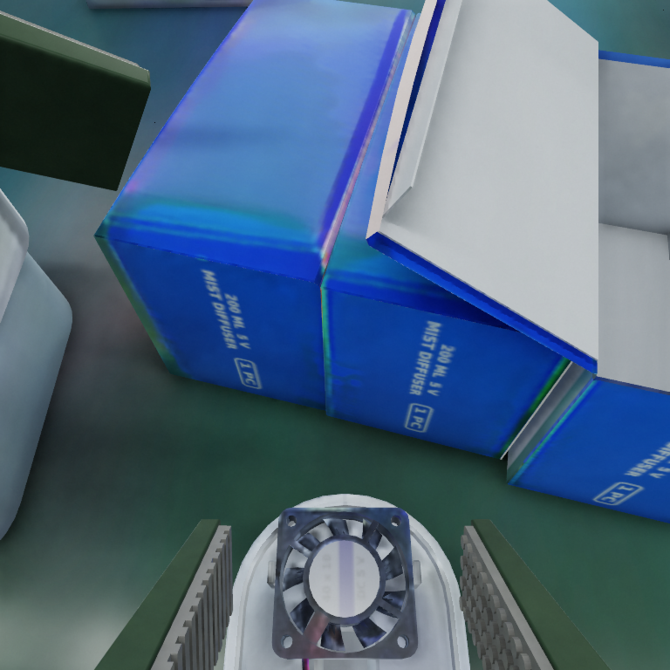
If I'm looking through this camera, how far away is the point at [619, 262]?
306 millimeters

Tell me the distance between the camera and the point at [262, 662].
147 millimeters

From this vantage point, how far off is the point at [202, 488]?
240 millimeters

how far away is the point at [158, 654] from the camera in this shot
85 millimeters

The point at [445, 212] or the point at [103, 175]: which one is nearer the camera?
The point at [103, 175]

